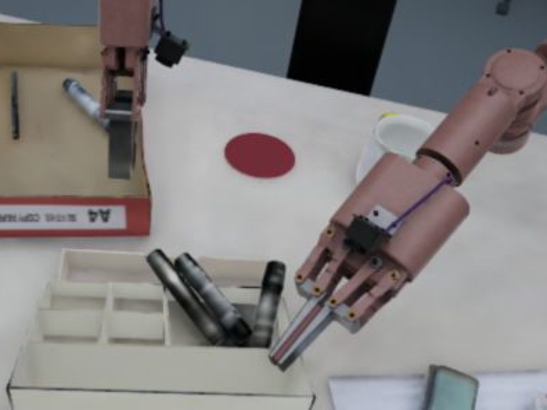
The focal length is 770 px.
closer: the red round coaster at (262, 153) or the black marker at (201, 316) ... black marker
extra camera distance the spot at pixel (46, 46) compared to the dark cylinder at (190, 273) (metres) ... 0.32
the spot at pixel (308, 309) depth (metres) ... 0.62
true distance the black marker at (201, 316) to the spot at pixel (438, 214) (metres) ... 0.23
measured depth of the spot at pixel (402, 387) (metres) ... 0.74
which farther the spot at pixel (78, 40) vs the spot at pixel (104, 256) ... spot at pixel (78, 40)
